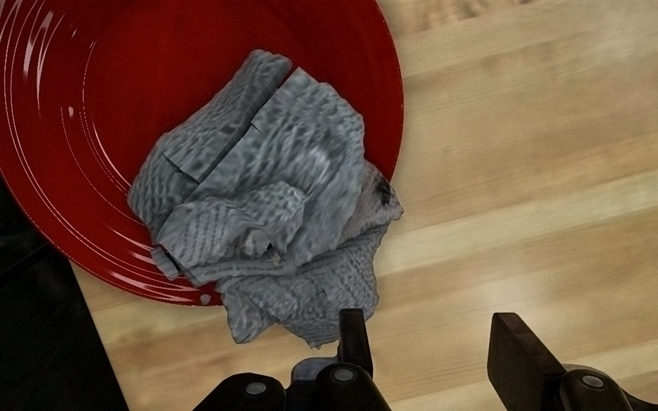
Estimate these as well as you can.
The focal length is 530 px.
Input: The spot at (284, 169) and the spot at (502, 209): which one is nearer to the camera?
Output: spot at (284, 169)
Input: Less than 17 cm between the lens and the spot at (124, 87)? Reply YES or NO.
Output: NO
Input: The spot at (350, 349) closer than the spot at (407, 166)? Reply YES or NO.
Output: YES
Input: Need depth of the spot at (380, 70) from the camera. In centimetres, please. Roughly is fine.
Output: 33
Input: Camera distance of the spot at (145, 281)? In centimetres, please. Roughly is fine.
Output: 36
Input: Not the pixel distance, the real one: how far is the spot at (407, 166) from the spot at (502, 209)? In centimetres, please. Roughly is fine.
Output: 8
